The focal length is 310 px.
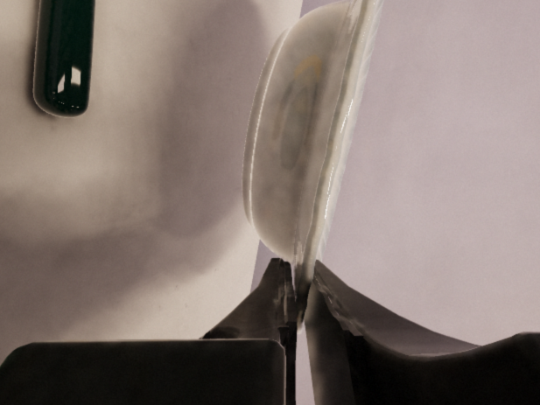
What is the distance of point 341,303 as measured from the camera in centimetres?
8.3

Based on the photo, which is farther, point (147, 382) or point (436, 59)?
point (436, 59)

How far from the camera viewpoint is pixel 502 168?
0.37m

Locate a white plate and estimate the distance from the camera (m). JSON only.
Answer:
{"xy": [304, 120], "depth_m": 0.115}

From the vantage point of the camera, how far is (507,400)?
0.085ft

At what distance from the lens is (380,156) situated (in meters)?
0.41

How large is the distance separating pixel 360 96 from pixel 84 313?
0.24m

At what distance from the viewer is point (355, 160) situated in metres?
0.42

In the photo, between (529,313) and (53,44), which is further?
(529,313)

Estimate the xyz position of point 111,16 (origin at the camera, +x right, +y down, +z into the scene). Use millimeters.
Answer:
(-62, -73, 120)

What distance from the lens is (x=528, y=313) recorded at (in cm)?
38.0

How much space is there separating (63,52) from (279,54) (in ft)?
0.26

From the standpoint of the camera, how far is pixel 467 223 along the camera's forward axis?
0.39 metres

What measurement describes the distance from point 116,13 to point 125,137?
0.164ft

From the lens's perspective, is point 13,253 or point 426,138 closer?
point 13,253

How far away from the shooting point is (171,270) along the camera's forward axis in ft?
0.69

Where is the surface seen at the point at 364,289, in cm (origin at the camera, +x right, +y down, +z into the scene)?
(13.2, 12.1, 43.6)

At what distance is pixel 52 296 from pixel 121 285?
0.130ft
